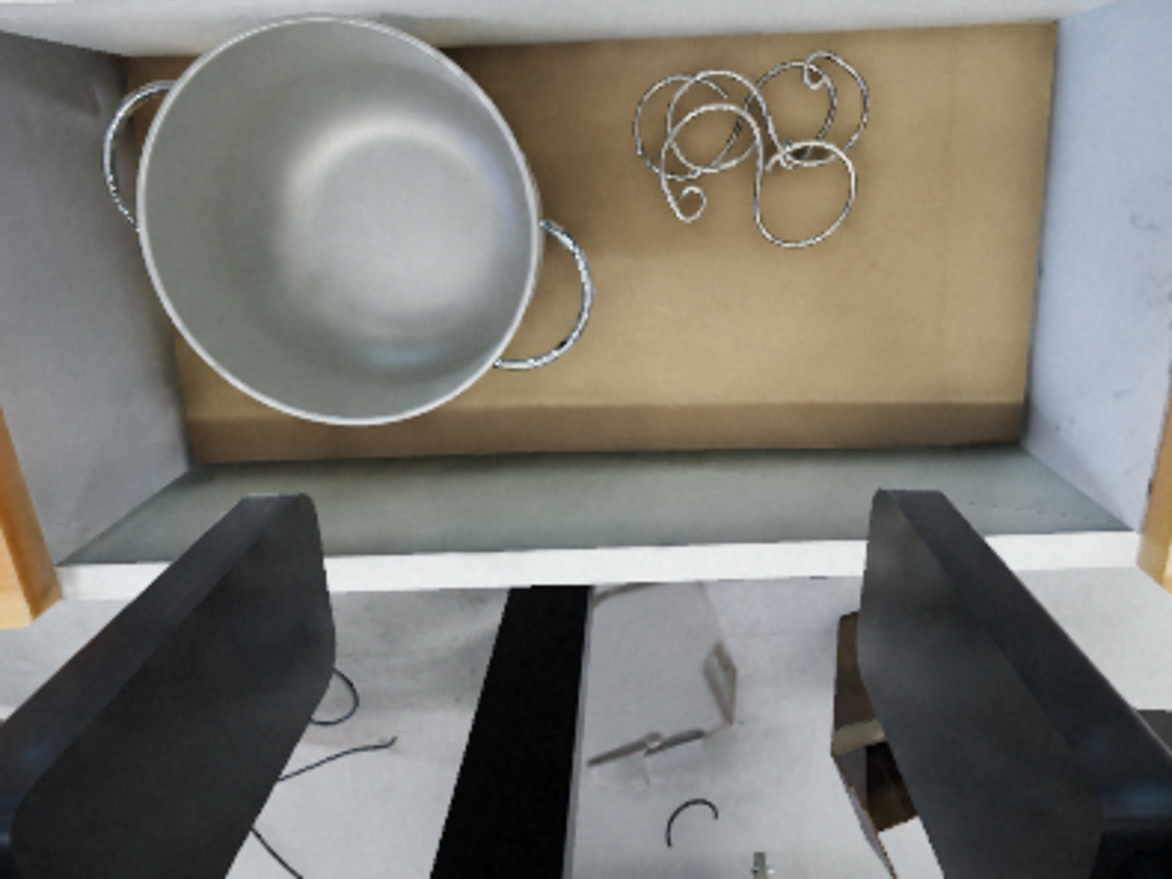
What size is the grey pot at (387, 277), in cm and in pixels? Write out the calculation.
Real span: about 12.3 cm
Edge pixels: (175, 321), (511, 131)
Apparent span = sqrt((511 - 175)^2 + (321 - 131)^2) = 386 px
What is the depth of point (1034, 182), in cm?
26.3
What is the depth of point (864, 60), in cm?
25.6
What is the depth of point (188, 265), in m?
0.23
